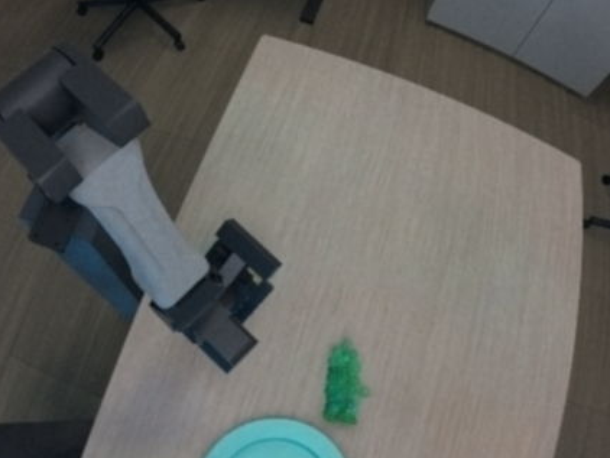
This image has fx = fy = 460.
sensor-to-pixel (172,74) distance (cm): 181.0
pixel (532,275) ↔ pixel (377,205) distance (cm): 35.6
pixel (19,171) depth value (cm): 154.1
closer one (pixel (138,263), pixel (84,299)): pixel (138,263)
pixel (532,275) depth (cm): 85.6
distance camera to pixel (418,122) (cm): 94.7
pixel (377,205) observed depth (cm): 85.2
